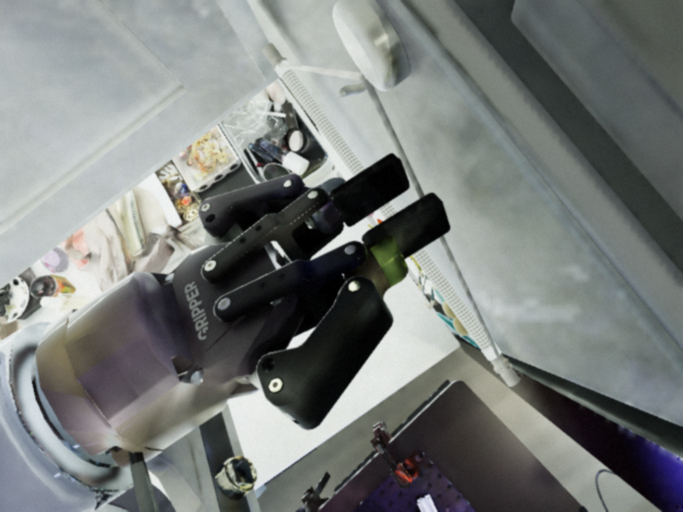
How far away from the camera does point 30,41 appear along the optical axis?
0.29m

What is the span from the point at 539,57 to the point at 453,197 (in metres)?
0.10

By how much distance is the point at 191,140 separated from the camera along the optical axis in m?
0.49

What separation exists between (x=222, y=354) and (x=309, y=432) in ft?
2.52

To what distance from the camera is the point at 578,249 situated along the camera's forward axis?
5.08 inches

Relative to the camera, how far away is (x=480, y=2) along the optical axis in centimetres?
13.5

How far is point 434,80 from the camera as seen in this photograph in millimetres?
149

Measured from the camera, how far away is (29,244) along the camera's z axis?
44.4 centimetres

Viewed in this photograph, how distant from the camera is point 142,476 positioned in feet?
0.67

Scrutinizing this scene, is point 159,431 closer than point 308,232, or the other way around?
point 159,431

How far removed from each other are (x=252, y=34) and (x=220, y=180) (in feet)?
1.89

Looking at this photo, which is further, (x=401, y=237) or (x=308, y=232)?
(x=308, y=232)

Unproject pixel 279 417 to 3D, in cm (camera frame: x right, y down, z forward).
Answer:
(-11.4, 29.7, 92.9)

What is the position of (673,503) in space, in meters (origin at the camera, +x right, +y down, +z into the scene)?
(0.149, 0.111, 0.227)

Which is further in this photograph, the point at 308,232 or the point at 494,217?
the point at 308,232

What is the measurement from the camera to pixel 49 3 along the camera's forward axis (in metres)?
0.28

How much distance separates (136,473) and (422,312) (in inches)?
29.44
